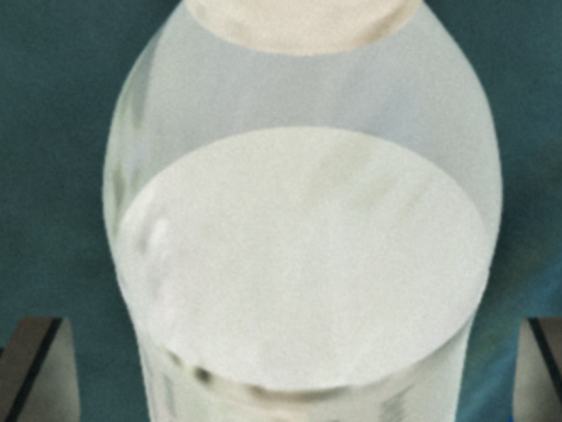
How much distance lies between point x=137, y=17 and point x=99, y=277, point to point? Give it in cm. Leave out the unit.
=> 6.2
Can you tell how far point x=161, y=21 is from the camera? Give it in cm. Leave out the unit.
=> 17.4
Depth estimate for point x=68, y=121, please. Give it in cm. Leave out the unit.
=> 18.8
